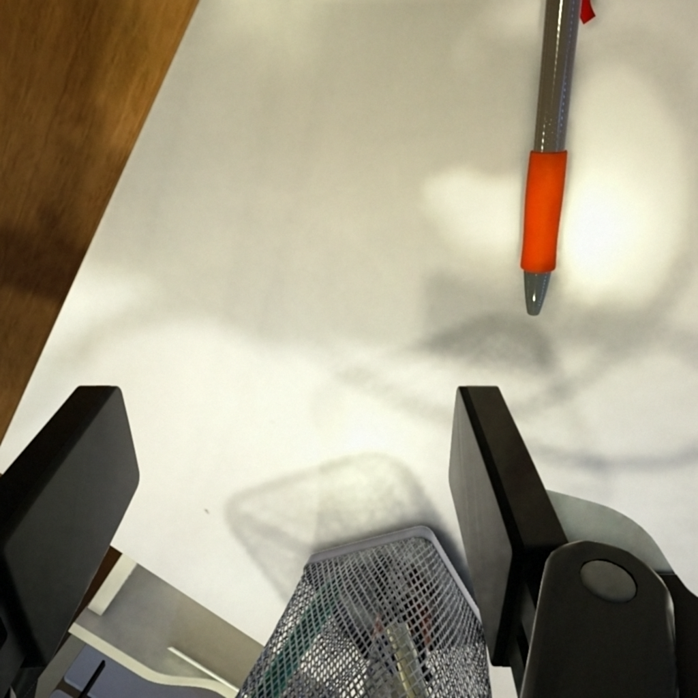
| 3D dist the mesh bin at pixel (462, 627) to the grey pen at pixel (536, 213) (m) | 0.172 |
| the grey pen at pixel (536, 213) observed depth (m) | 0.183 |
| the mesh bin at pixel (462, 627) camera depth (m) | 0.243 |
